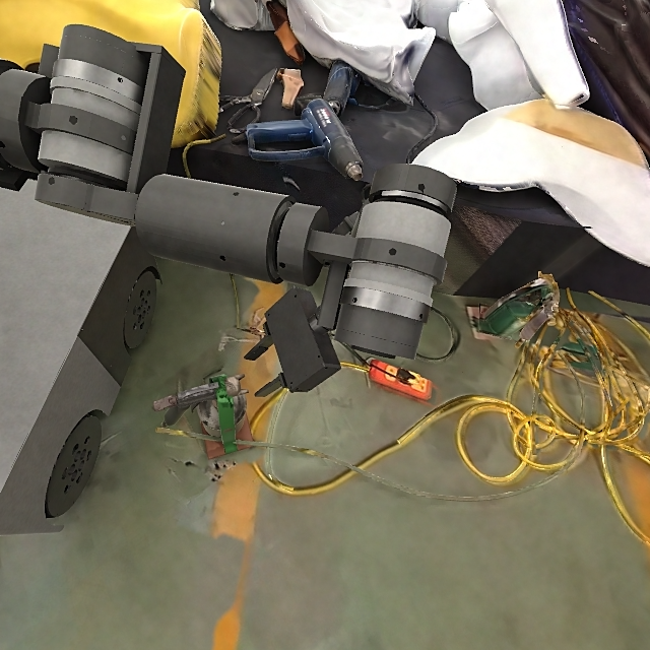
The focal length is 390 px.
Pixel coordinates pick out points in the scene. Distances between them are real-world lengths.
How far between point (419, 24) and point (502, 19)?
396 mm

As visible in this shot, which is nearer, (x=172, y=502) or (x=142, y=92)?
(x=142, y=92)

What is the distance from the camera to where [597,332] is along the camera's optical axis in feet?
4.08

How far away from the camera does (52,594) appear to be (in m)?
0.71

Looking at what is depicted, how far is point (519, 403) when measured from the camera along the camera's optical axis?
1094 mm

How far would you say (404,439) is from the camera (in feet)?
3.19

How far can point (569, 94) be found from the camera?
927 millimetres

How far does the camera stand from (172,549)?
782 millimetres

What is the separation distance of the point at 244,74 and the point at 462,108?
59.5 cm

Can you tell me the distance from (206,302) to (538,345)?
3.212ft

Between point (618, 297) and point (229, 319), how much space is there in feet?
4.29

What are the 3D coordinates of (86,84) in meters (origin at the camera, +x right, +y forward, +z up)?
(-0.197, 0.322, 0.198)

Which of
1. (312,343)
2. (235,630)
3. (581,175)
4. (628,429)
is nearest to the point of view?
(312,343)

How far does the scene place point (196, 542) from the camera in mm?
796

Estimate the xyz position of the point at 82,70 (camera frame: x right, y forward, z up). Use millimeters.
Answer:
(-199, 321, 209)

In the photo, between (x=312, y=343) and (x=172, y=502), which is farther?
(x=172, y=502)

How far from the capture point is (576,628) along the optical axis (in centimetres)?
86.6

